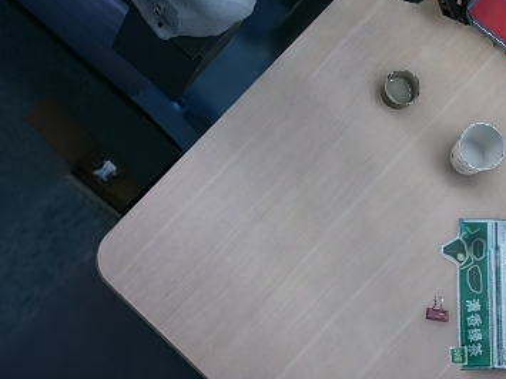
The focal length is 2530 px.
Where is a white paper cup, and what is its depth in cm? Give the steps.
Pixel: (489, 144)
Edge pixels: (466, 174), (492, 126)
Span in pixels = sqrt((492 - 466)^2 + (174 - 126)^2) = 55 px
Physical span ≈ 8.9 cm
Distance from the camera = focal length * physical span / span in pixels = 2530 * 8.9 / 55 = 409.4 cm
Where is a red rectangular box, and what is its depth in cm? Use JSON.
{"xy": [495, 13], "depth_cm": 399.6}
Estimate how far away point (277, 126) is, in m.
3.896
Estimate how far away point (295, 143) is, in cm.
389.8
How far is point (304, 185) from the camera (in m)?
3.887
